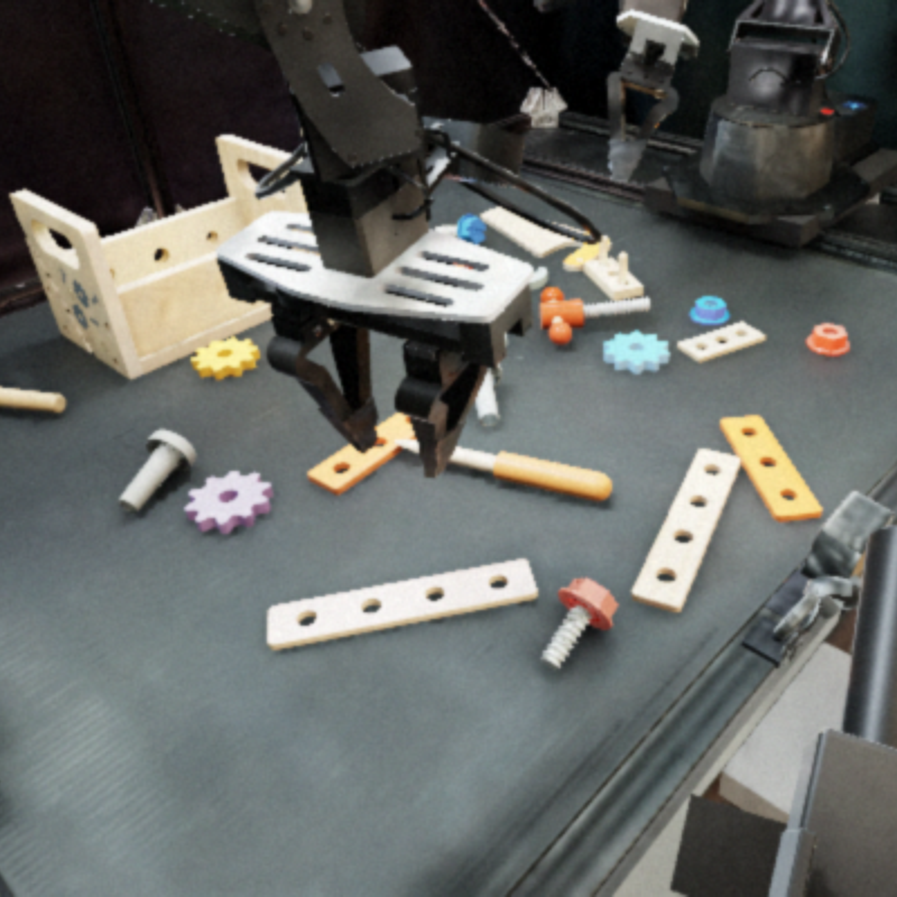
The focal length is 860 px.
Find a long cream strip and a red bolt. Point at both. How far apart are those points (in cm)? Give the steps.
Long cream strip: pixel (353, 620), depth ≈ 47.6 cm
Red bolt: pixel (599, 608), depth ≈ 44.8 cm
Gap across the image ≈ 13.5 cm
Depth gap = 47.6 - 44.8 = 2.8 cm
Distance = sqrt(gap across the image^2 + depth gap^2) = sqrt(13.5^2 + 2.8^2) = 13.8 cm
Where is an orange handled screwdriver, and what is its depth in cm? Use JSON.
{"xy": [566, 478], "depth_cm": 55.6}
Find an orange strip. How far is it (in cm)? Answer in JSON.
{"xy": [756, 447], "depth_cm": 59.5}
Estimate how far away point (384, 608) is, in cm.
48.2
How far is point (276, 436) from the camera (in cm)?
63.2
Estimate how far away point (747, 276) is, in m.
0.83
